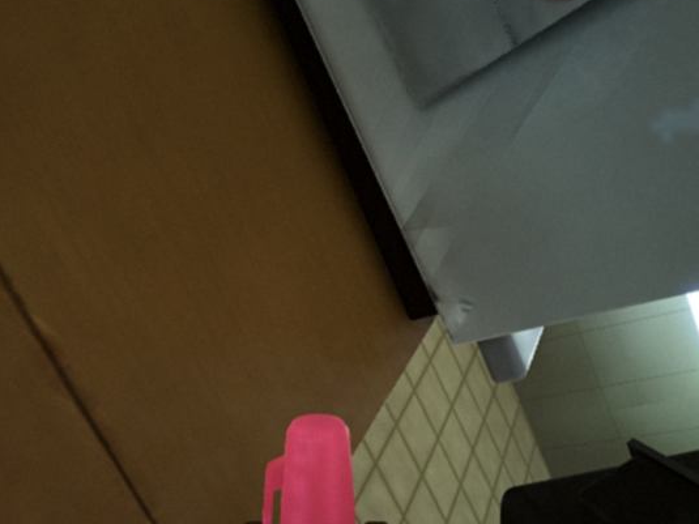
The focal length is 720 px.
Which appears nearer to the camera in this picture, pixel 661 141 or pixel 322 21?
pixel 661 141

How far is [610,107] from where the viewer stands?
20.67 inches

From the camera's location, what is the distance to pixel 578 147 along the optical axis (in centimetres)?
54.3

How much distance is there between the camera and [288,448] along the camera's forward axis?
0.119 m

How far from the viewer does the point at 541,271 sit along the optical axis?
58.7 cm

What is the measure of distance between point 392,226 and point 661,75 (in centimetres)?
24.5

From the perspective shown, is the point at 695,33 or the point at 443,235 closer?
the point at 695,33

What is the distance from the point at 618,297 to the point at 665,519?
45.9cm

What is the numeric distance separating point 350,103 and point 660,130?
0.235 metres

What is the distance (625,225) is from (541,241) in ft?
0.206

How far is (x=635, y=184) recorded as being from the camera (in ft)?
1.761

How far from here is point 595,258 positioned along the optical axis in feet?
1.859

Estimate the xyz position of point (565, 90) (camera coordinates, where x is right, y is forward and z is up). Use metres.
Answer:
(0.156, 0.533, 0.124)

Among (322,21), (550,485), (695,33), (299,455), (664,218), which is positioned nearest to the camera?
(299,455)

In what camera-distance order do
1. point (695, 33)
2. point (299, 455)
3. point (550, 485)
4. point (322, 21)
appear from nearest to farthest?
point (299, 455)
point (550, 485)
point (695, 33)
point (322, 21)

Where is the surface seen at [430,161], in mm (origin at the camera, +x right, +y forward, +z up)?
(65, 590, 81)

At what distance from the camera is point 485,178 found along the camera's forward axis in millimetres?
578

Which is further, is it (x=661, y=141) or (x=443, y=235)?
(x=443, y=235)

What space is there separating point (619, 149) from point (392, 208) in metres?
0.184

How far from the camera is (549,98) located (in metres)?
0.539

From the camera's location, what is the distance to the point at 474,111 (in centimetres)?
56.2

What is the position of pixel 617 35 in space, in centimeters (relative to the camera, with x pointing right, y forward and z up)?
(18.4, 50.8, 15.5)

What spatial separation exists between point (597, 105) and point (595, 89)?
1.1 centimetres
